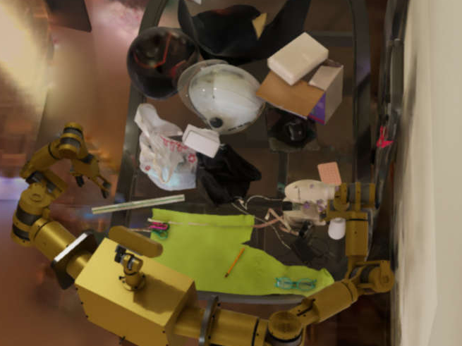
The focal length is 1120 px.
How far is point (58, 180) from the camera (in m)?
3.77
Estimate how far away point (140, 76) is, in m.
4.12
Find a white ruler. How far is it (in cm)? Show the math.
Position in the image: (123, 205)
Endpoints: (92, 211), (184, 197)
Size in the image = sqrt((184 - 92)^2 + (211 - 197)^2) = 93 px
Actual size ≈ 33.5 cm
Depth = focal length * actual size / size in the image = 1120 * 33.5 / 93 = 403.4 cm
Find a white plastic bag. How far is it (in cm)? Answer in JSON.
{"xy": [180, 168], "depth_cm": 398.2}
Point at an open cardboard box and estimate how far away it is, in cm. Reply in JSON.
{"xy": [313, 91], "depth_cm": 394.2}
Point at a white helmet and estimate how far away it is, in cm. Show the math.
Position in the image: (207, 89)
Endpoints: (192, 65), (252, 123)
Size in the image = sqrt((252 - 192)^2 + (123 - 65)^2) = 83 px
Actual size ≈ 30.2 cm
Depth = focal length * actual size / size in the image = 1120 * 30.2 / 83 = 407.5 cm
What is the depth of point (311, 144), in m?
4.08
